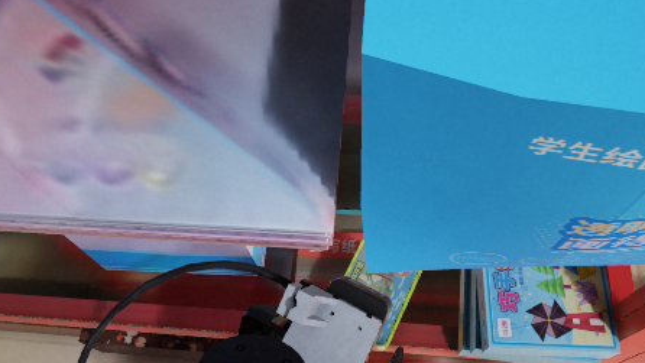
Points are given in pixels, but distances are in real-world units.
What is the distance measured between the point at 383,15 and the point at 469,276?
16.53 inches

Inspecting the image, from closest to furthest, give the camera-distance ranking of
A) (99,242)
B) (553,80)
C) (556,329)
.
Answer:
(553,80)
(556,329)
(99,242)

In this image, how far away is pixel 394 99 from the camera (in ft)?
0.494

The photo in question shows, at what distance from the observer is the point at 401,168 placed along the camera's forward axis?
18.0 cm

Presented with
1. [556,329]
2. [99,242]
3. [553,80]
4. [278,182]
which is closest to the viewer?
[553,80]

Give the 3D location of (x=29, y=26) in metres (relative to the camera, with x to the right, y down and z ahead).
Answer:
(-0.157, -0.083, 0.300)

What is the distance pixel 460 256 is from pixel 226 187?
0.104 meters

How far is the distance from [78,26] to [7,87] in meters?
0.048

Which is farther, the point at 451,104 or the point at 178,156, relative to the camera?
the point at 178,156

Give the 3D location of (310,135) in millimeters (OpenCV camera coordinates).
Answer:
(-6, -21, 256)

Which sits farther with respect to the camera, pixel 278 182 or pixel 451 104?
pixel 278 182

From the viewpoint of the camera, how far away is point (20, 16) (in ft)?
0.996

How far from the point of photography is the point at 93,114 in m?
0.269

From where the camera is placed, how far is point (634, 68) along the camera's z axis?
133 millimetres

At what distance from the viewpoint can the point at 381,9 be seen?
14.6 centimetres

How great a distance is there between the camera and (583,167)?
150mm

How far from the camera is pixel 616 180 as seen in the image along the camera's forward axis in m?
0.152

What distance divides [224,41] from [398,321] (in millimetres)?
329

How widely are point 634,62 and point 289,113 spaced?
0.512 ft

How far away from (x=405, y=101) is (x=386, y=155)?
3.0 cm

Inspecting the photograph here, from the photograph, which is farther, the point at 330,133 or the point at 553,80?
the point at 330,133

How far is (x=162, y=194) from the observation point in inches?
9.69

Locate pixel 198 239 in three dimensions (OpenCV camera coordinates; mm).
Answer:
(-58, 27, 257)
